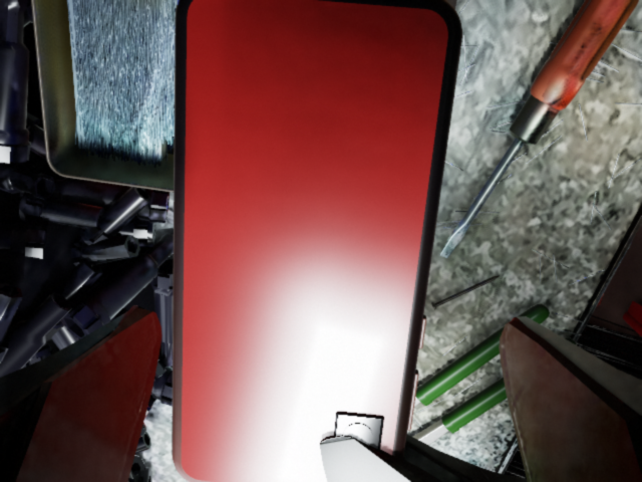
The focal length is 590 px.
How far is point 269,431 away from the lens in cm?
20.1

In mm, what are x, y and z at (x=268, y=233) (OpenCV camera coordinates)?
(-16, -2, 181)

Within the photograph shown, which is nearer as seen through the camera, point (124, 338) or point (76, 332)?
point (124, 338)

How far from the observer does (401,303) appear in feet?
0.606

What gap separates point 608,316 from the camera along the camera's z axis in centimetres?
122.1

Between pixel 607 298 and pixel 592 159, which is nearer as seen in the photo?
pixel 592 159

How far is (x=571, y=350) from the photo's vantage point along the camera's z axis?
0.383 ft

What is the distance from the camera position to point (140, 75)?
287mm

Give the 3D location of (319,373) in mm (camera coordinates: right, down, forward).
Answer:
(0, 43, 193)

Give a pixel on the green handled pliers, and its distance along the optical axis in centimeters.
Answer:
[460, 367], 37.0 centimeters

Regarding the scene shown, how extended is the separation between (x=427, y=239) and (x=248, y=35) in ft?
0.258

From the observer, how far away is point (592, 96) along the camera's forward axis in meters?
0.301

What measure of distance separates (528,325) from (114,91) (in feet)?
0.774

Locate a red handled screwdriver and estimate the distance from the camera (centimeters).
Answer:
(571, 63), 27.5 centimeters

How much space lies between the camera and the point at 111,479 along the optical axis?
4.75 inches

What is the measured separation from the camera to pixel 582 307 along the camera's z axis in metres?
0.357

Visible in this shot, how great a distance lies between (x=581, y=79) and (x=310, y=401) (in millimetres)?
198

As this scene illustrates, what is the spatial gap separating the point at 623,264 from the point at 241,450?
1.146 m

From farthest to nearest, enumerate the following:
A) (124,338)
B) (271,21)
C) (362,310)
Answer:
(362,310)
(271,21)
(124,338)
